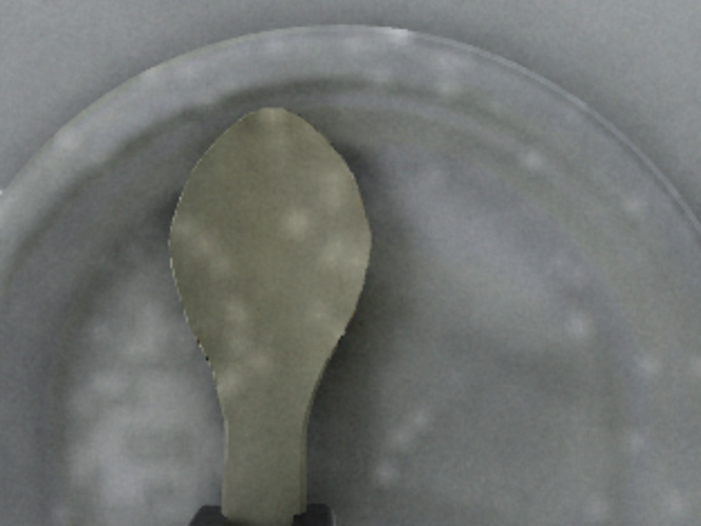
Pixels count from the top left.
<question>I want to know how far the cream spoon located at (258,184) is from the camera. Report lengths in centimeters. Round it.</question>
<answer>It's about 9 cm away.</answer>
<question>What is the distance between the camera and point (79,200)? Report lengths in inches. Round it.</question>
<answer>I'd say 3 in.</answer>
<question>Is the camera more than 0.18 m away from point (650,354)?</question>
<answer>no</answer>
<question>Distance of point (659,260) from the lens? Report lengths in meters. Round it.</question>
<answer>The depth is 0.09 m.</answer>
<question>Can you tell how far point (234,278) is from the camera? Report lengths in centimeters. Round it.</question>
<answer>It's roughly 9 cm from the lens.</answer>
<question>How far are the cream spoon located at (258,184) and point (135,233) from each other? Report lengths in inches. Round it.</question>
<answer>Straight line: 1 in.</answer>
